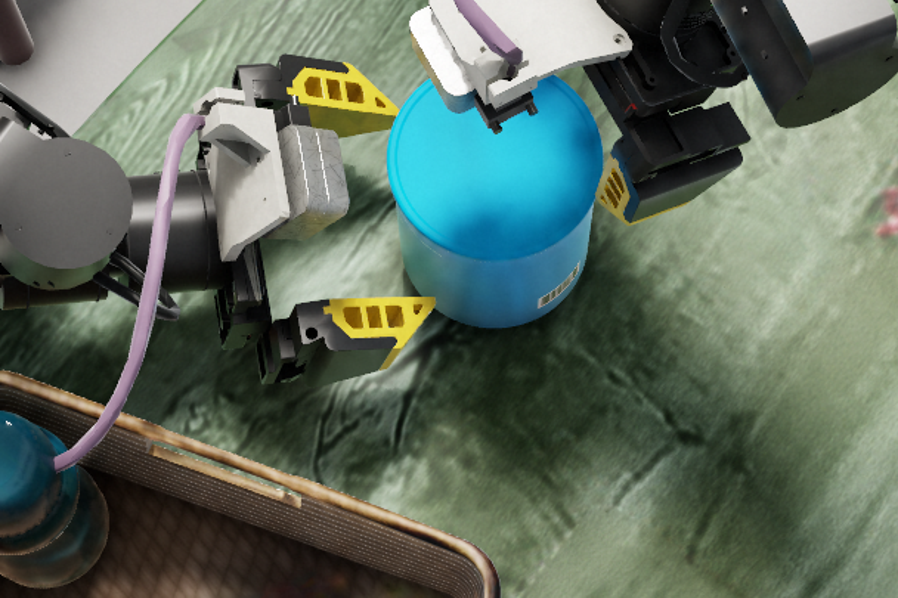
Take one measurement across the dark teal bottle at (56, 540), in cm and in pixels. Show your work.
Actual span ≈ 5.6 cm
Edges: (17, 583), (101, 493)
Apparent span = √((101 − 17)² + (583 − 493)²) = 123 px
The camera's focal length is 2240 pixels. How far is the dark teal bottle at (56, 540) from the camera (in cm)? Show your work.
Depth = focal length × actual span / apparent span = 2240 × 5.6 / 123 = 102.0 cm
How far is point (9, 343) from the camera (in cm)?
112.2
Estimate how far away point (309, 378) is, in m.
1.07
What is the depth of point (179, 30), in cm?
118.2
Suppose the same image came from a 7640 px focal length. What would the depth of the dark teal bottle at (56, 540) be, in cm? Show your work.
Depth = focal length × actual span / apparent span = 7640 × 5.6 / 123 = 347.8 cm
